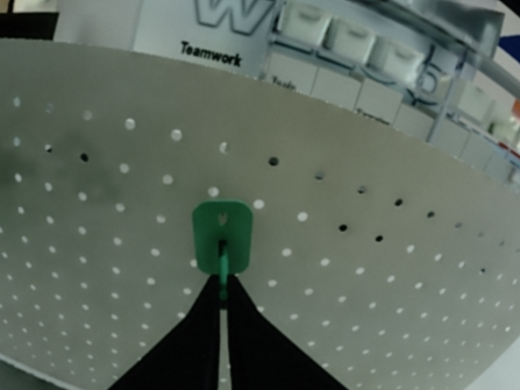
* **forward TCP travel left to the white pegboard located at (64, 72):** 77 mm
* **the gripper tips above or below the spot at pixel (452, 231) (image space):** below
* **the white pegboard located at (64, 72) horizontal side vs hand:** left
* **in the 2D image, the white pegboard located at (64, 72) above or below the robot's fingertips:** above
